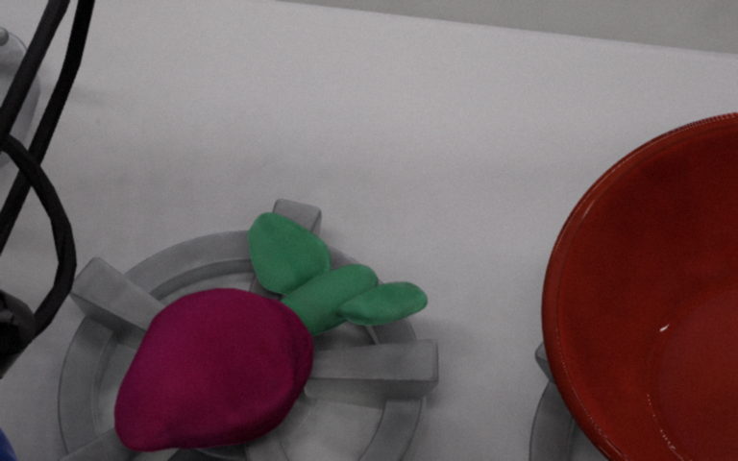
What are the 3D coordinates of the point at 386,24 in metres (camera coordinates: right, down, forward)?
(0.007, -0.081, 1.029)

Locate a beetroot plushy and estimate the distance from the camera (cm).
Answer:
[193, 394], 88.3 cm

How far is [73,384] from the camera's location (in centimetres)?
93.9

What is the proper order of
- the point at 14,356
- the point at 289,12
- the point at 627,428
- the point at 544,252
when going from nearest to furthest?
the point at 14,356, the point at 627,428, the point at 544,252, the point at 289,12

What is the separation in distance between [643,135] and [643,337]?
0.111 metres

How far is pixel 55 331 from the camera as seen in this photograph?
0.965 m

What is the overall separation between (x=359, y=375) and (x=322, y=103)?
0.137 m

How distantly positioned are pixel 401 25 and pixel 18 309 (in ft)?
1.163

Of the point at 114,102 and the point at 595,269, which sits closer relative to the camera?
the point at 595,269

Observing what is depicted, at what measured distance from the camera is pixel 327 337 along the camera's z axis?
948mm

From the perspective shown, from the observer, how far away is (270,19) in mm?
1034

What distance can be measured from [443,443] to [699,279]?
0.107m

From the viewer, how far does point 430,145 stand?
99.8 centimetres

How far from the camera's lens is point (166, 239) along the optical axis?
3.225 ft

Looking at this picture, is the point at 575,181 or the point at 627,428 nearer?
the point at 627,428

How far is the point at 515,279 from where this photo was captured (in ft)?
3.164

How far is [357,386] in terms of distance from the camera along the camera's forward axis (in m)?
0.922

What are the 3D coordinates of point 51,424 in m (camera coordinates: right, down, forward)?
(-0.114, 0.070, 0.945)
